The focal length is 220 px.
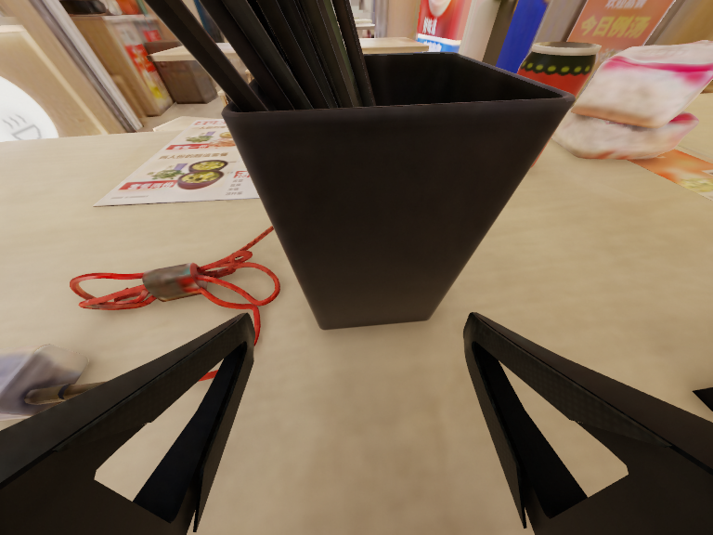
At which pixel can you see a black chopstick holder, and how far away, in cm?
[406, 205], 7.2 cm

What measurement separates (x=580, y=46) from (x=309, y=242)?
0.353 metres

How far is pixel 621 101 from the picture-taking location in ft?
0.875

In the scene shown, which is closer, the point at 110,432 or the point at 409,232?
the point at 110,432

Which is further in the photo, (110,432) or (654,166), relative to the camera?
(654,166)

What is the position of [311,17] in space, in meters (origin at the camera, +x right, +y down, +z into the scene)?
(-0.016, -0.087, 0.075)

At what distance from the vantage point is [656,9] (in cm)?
28.2

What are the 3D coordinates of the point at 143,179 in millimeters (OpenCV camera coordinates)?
(-282, -116, 285)

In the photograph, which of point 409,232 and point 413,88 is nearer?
point 409,232

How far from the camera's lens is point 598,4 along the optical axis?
0.315m

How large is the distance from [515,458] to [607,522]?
23mm

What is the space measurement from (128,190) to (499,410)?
0.412 meters

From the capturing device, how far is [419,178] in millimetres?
65

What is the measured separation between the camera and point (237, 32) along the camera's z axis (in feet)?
0.204

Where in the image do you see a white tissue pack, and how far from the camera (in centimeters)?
(639, 97), 25.6 centimeters

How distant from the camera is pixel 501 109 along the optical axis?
0.171 ft

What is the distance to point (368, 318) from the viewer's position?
13.9cm

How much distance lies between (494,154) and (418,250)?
0.041 meters

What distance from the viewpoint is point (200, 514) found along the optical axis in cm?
6.5
